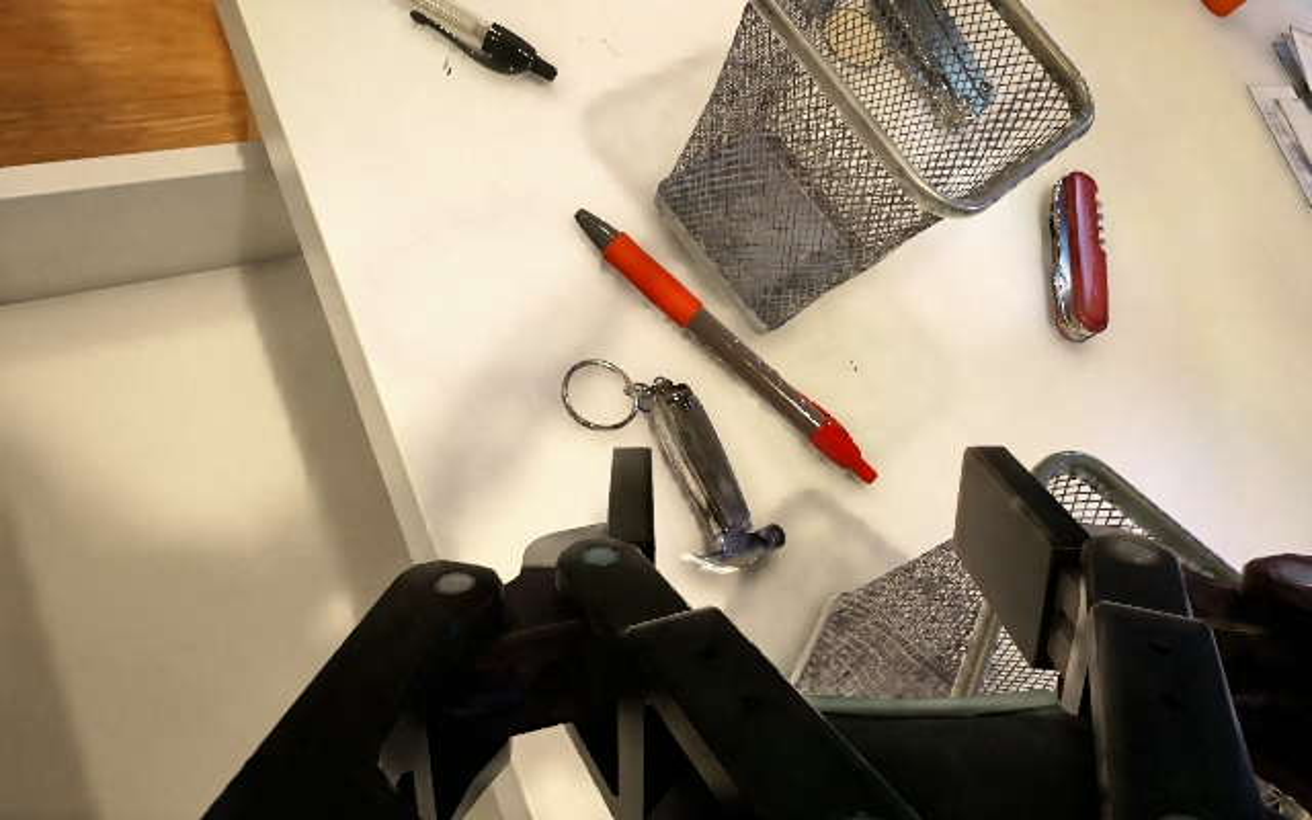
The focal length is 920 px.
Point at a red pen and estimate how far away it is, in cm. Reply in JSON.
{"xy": [675, 304], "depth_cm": 32.2}
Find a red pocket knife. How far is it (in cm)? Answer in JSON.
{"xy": [1085, 263], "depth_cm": 41.3}
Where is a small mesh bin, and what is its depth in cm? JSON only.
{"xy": [790, 224], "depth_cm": 36.9}
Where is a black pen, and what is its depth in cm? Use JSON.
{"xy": [495, 44], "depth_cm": 33.4}
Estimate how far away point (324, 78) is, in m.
0.311
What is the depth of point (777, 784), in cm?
7.7
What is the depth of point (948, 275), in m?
0.398
